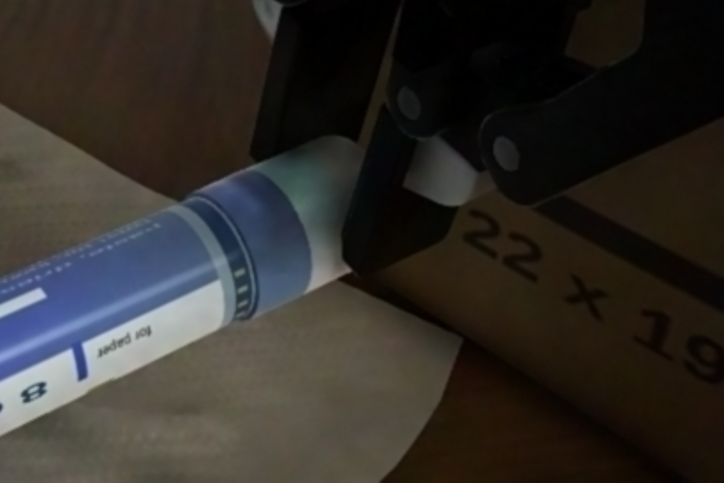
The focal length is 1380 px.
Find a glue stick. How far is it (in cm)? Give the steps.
Location: (2, 376)
Opposite edges: (5, 277), (64, 404)
Span in the image = √((64 - 5)² + (404 - 277)²) = 140 px
Actual span ≈ 2.2 cm
Depth = focal length · actual span / span in the image = 1380 · 2.2 / 140 = 21.7 cm
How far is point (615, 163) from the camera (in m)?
0.176
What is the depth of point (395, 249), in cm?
23.9
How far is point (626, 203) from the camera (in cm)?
25.3
